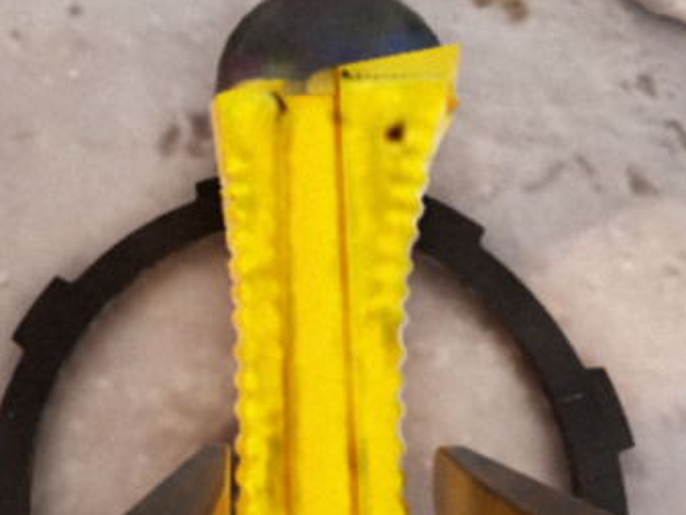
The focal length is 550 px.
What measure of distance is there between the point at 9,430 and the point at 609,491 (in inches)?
4.27

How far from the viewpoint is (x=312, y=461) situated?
0.080m

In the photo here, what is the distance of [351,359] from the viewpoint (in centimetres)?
8.2

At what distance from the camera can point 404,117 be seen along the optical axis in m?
0.092

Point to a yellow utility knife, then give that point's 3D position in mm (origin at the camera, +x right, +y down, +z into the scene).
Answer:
(326, 391), at (-3, 19, 82)

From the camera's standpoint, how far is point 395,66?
9.3cm

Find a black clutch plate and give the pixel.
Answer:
[45, 345]

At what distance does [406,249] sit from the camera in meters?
0.088

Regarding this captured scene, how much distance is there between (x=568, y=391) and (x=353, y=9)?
0.264ft

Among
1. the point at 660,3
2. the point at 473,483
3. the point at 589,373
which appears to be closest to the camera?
the point at 473,483

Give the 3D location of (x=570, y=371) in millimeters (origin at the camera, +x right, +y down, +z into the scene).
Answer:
(41, 21, 116)

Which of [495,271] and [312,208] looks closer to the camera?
[312,208]

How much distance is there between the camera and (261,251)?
0.083 metres

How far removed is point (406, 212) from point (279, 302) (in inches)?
0.95

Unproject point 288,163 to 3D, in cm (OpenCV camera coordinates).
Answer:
(-0.9, -1.5, 8.8)

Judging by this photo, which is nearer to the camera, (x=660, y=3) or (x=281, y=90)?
(x=281, y=90)

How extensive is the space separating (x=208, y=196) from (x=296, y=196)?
31 millimetres

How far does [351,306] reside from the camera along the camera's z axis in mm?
83

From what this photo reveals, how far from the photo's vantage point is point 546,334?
0.381 feet
